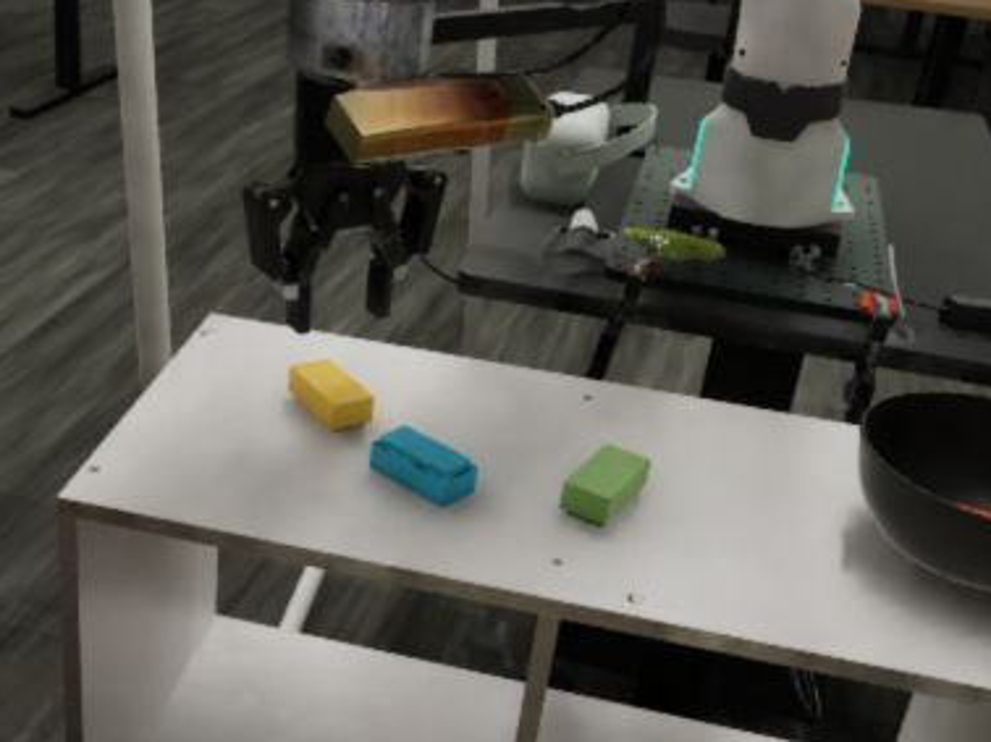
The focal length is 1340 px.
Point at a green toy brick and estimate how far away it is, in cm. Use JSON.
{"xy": [585, 486], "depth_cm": 83.4}
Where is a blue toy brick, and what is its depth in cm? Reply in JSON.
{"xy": [418, 465], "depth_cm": 85.1}
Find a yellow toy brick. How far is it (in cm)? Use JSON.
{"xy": [334, 410], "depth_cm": 90.7}
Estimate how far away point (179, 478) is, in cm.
85.5
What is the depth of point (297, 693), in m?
1.133
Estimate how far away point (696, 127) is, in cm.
185.8
